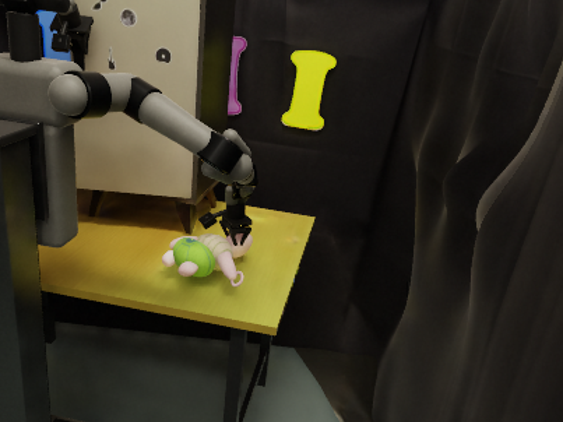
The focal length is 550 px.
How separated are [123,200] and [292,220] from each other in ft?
2.098

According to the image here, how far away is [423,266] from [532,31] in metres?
0.745

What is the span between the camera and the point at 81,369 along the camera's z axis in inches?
89.65

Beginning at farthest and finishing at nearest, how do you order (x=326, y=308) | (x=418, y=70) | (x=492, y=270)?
(x=326, y=308), (x=418, y=70), (x=492, y=270)

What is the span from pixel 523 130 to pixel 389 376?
3.620 ft

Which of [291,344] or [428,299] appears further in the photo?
[291,344]

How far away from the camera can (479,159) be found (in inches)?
55.77

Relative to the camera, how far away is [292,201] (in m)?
2.297

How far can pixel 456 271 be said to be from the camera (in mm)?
1478

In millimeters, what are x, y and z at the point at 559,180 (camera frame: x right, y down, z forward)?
(427, -45, 850)

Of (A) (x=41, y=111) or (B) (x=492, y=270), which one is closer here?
(B) (x=492, y=270)

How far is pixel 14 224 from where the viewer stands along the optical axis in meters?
1.128

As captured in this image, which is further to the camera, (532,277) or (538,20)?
(538,20)

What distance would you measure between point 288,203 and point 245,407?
32.93 inches

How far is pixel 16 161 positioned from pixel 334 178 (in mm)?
1374

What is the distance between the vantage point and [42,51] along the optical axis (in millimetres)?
2135

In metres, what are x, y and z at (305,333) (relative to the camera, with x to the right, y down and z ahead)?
(0.111, 0.574, 2.559)

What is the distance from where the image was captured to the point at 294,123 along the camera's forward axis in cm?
218.3

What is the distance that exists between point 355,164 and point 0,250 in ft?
4.724

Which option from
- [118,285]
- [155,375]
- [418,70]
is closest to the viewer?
[118,285]

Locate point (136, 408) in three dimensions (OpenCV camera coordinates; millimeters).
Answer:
(-562, 765, 2098)

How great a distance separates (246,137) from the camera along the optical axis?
220.3 cm

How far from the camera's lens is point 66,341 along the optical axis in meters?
2.442
